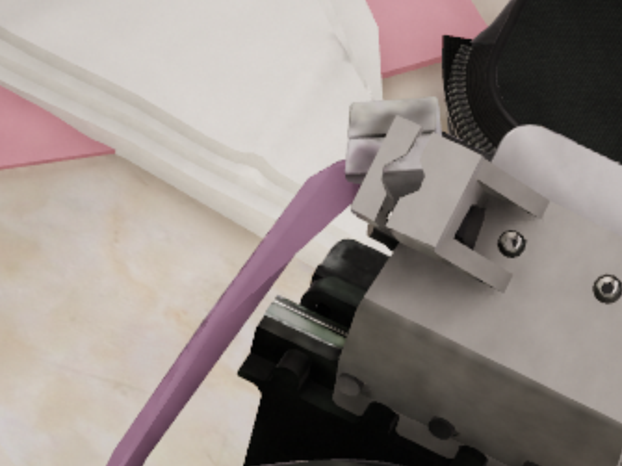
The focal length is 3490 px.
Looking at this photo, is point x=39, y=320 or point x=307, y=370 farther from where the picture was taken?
Point x=39, y=320
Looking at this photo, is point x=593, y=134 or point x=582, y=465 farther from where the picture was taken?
Point x=593, y=134
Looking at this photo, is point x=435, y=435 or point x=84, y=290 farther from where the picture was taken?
Point x=84, y=290
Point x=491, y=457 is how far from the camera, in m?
Roughly 0.687 m
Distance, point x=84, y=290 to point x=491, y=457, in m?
Roughly 0.273 m
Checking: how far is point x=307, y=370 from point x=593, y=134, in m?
Roughly 0.301 m
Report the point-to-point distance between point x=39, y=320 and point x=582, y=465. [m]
Roughly 0.292 m
